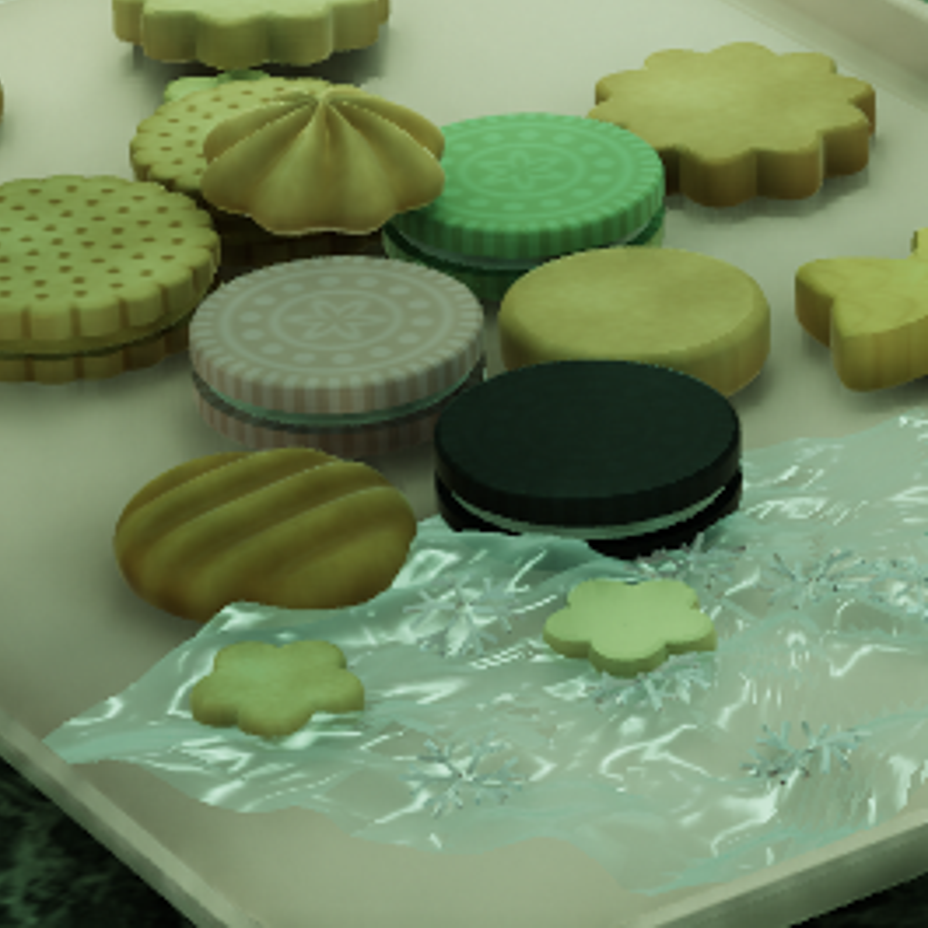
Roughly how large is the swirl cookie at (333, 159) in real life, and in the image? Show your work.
Physical size ≈ 3.3 cm
Opposite edges: (206, 159), (441, 159)
Apparent size = 441 - 206 = 235 px
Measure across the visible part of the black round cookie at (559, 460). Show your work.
Physical size ≈ 4.0 cm
Opposite edges: (435, 460), (738, 460)
Apparent size = 738 - 435 = 303 px
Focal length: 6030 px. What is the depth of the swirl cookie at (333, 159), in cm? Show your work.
Depth = focal length · physical size / apparent size = 6030 · 3.3 / 235 = 84.7 cm
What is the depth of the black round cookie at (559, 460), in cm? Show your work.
Depth = focal length · physical size / apparent size = 6030 · 4.0 / 303 = 79.6 cm
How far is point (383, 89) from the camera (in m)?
0.92
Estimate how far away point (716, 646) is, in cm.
76.0
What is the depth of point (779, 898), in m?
0.70
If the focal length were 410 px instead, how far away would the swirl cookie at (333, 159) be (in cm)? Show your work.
Depth = focal length · physical size / apparent size = 410 · 3.3 / 235 = 5.8 cm
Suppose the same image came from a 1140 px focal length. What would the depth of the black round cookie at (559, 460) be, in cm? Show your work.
Depth = focal length · physical size / apparent size = 1140 · 4.0 / 303 = 15.0 cm
